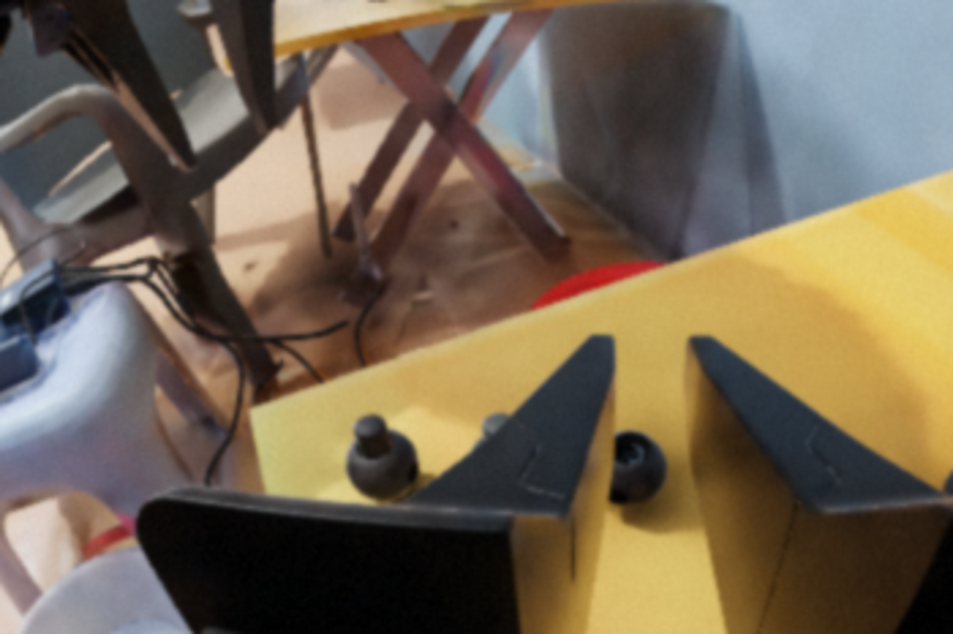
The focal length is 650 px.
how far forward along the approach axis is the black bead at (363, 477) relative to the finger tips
1.1 cm

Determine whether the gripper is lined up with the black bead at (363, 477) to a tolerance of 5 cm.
No

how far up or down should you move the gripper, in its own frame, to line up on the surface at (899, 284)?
Down: 3.1 cm

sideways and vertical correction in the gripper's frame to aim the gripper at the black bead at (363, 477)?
Left: 6.1 cm, down: 3.9 cm

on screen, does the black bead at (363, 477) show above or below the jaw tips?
Below

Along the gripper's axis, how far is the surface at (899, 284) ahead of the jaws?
11.1 cm

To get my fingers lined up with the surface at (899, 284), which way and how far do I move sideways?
Right: 10.4 cm

